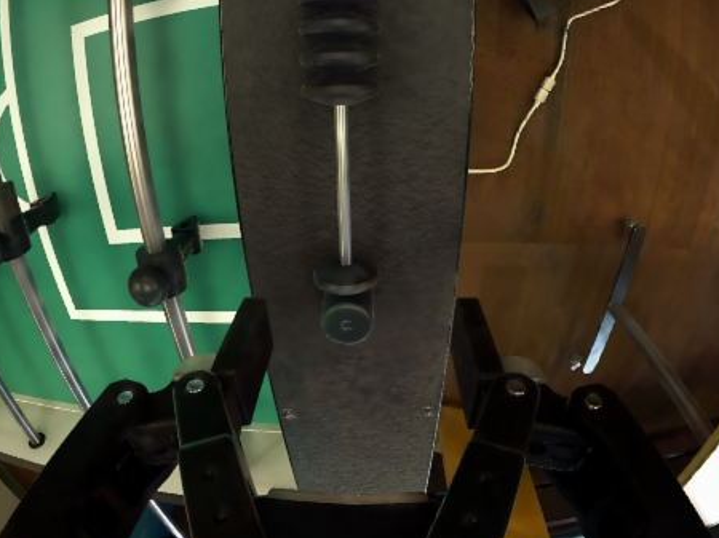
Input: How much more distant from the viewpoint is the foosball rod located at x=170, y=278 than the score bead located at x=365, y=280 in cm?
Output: 6.8 centimeters
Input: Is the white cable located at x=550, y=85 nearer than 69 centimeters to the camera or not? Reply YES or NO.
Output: NO
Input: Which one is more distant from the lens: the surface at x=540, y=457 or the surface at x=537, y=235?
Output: the surface at x=537, y=235
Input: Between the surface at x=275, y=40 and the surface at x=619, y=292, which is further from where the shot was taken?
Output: the surface at x=619, y=292
